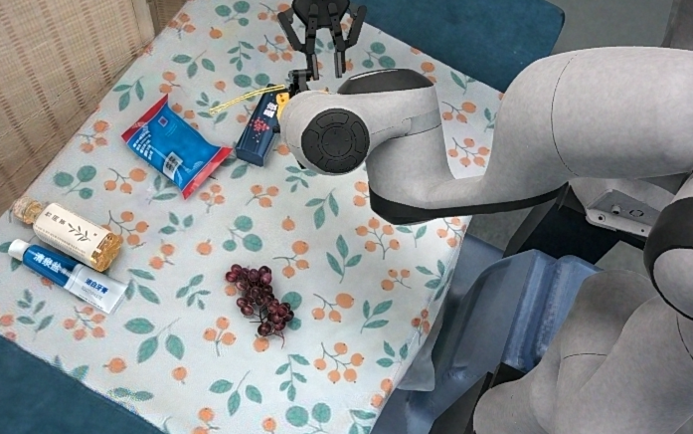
Along the camera's viewing axis, the surface at x=48, y=283 is 114.5 cm out.
Of the surface at x=16, y=101 and the yellow drink bottle located at x=57, y=228, the more distant from the viewpoint is the surface at x=16, y=101.
Measured from the camera, the surface at x=222, y=331 is 114.2 cm away.
The estimated depth of the surface at x=409, y=128 from the camera is 76.5 cm.
The surface at x=147, y=267 appears at a camera distance of 117.8 cm.
